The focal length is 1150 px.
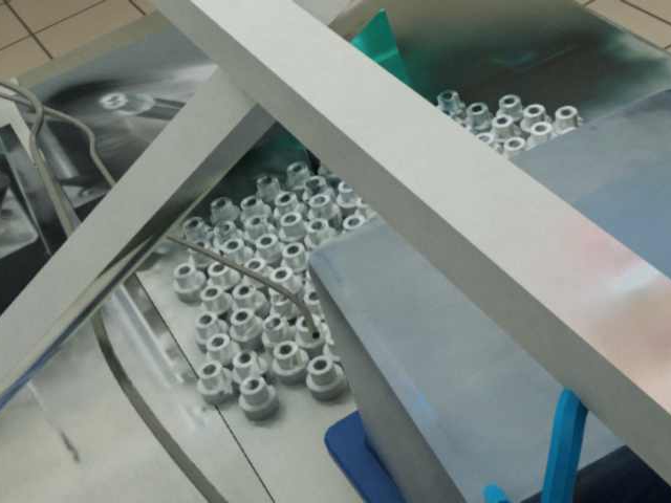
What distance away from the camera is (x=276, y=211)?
3.436ft

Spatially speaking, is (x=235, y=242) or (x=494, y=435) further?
(x=235, y=242)

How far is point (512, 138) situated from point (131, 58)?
415mm

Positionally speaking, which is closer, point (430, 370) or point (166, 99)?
point (430, 370)

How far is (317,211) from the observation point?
1.018 meters

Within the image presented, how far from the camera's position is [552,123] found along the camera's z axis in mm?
1049

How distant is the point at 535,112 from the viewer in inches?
41.46

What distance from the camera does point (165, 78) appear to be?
113.9 centimetres

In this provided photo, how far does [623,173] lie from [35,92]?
0.738 meters

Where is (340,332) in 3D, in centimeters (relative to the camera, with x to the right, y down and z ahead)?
(0.3, 4.4, 62.5)

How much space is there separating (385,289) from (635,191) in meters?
0.143

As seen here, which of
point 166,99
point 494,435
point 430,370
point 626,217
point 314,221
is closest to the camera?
point 494,435

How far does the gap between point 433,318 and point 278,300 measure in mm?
382

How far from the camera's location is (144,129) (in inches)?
42.36

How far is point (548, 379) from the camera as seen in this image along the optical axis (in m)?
0.524

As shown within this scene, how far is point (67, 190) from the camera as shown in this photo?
102.9 cm

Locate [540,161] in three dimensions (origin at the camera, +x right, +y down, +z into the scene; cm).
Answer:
(11.5, -5.0, 64.4)
